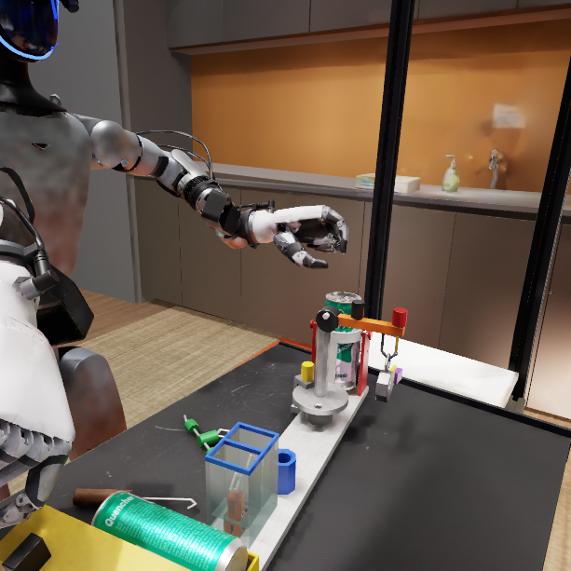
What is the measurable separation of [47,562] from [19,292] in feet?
0.614

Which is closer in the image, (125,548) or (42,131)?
(125,548)

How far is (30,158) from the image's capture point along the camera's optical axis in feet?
1.944

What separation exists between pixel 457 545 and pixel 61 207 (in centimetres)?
62.2

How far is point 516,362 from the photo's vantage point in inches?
32.79

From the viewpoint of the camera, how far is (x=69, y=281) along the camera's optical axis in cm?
43.9

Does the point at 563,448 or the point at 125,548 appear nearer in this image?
the point at 125,548

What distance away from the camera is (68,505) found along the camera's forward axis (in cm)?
50.5

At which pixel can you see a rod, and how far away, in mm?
(194, 428), 624 mm

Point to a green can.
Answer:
(341, 373)

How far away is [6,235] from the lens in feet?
1.183

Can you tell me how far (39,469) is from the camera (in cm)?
30.2

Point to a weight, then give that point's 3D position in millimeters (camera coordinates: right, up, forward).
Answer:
(383, 376), at (119, -110, 577)

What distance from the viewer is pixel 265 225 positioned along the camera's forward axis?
2.541ft

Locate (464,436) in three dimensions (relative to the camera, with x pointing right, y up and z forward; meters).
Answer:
(0.240, -0.202, 0.640)

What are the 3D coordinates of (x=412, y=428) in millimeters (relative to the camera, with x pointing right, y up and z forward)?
(174, -196, 653)

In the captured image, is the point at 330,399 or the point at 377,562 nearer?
the point at 377,562

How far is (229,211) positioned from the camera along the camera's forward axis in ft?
2.475

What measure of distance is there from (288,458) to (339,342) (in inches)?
8.16

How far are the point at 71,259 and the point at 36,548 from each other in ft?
1.566
